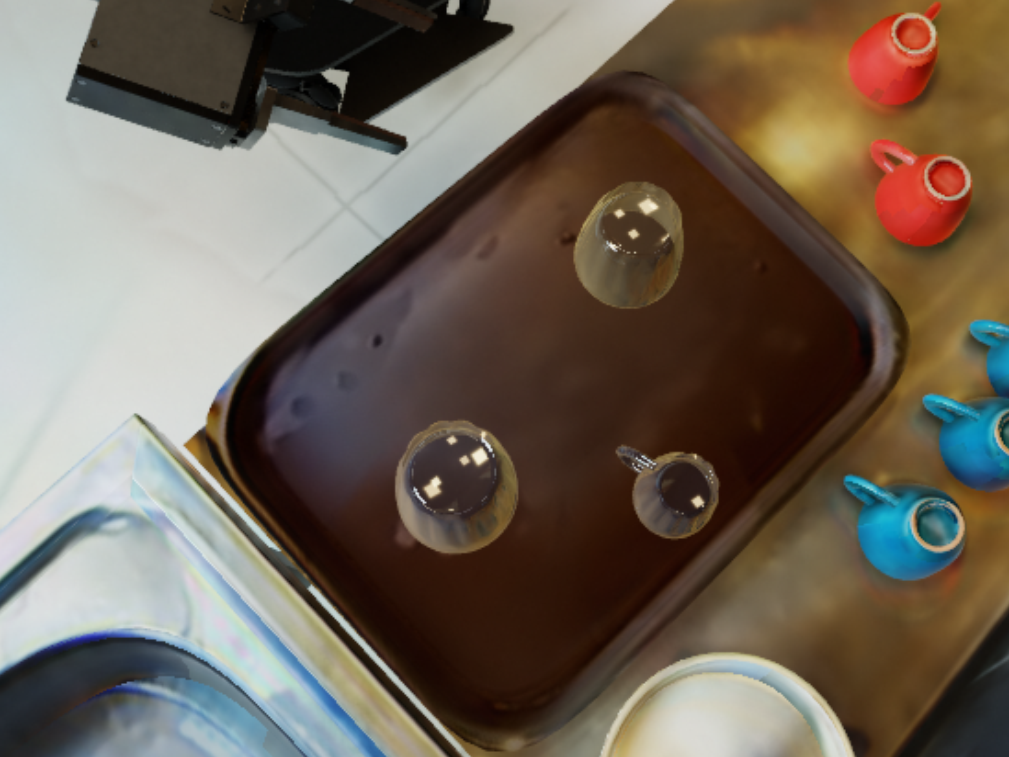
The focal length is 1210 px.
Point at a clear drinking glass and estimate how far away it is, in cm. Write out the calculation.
Pixel: (642, 267)
Opposite edges: (586, 222), (678, 268)
Span in pixels = sqrt((678 - 586)^2 + (268 - 222)^2) = 103 px
Real span ≈ 7.0 cm
Depth = focal length * real span / span in pixels = 1210 * 7.0 / 103 = 82.2 cm
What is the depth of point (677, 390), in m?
0.819
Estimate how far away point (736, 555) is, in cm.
77.1
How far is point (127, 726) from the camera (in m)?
0.821
